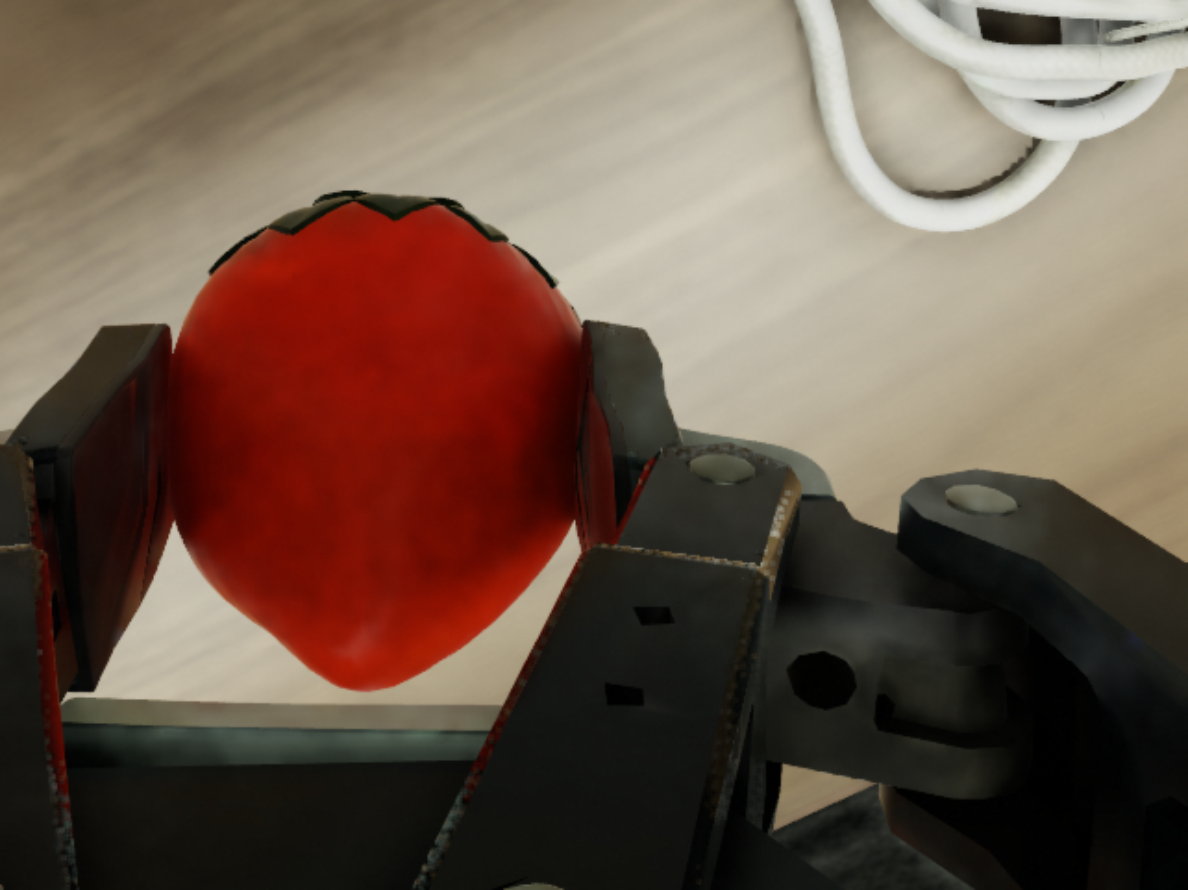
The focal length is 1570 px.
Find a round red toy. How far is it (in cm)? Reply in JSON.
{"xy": [413, 515], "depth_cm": 14.5}
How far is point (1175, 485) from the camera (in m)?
0.31
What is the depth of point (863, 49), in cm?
29.3
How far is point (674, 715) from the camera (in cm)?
8.1
